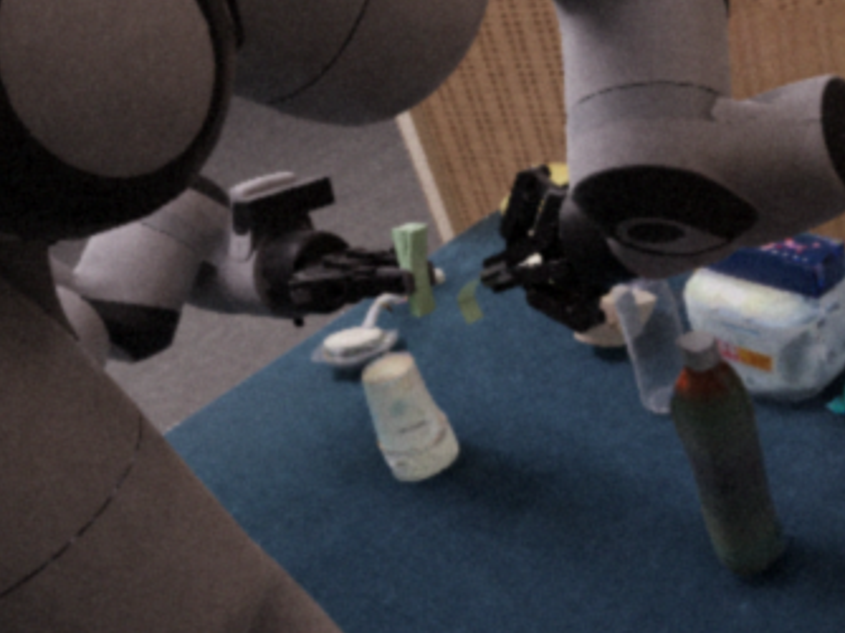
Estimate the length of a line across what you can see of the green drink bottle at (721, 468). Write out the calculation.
Physical span ~ 6.0 cm
Edges: (693, 478), (763, 455)
Span in the image = sqrt((763 - 693)**2 + (478 - 455)**2) = 74 px
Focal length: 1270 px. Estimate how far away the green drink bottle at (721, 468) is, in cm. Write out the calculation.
Distance = focal length * physical span / span in the image = 1270 * 6.0 / 74 = 103.0 cm
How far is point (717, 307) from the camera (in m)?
1.213
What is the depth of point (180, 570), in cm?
45.0
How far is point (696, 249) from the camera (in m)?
0.745
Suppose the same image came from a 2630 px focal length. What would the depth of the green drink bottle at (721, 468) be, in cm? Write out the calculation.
Distance = focal length * physical span / span in the image = 2630 * 6.0 / 74 = 213.2 cm
